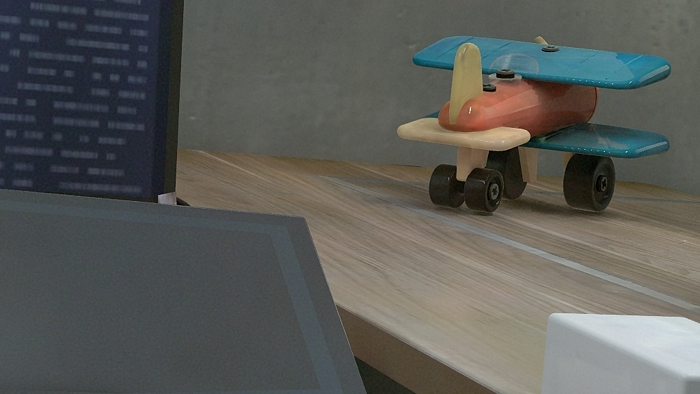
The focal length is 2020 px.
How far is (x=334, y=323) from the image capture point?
1052 millimetres

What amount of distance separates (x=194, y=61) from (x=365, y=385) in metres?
0.43

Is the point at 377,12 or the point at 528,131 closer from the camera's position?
the point at 528,131

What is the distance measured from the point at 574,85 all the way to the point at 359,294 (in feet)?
2.41

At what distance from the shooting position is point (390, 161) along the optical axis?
2318 mm

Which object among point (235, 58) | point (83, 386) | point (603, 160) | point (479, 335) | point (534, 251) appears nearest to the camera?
point (83, 386)

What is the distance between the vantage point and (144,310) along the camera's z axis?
102.2cm

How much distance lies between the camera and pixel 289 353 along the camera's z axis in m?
1.03

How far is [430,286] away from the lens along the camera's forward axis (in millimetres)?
1315

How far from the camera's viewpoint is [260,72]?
225.8 cm

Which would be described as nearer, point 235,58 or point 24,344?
point 24,344

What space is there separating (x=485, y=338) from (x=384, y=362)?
5.8cm

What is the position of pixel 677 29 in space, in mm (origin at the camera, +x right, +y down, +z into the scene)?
(392, -201, 2416)

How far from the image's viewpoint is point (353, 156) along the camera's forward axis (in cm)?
230.3

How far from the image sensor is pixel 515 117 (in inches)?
72.75

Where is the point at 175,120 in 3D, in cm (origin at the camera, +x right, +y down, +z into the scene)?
(-12.9, -5.7, 149.3)

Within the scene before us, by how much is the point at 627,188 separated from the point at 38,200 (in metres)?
1.33

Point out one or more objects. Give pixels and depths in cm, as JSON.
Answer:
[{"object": "toy airplane", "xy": [504, 111], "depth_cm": 183.4}]
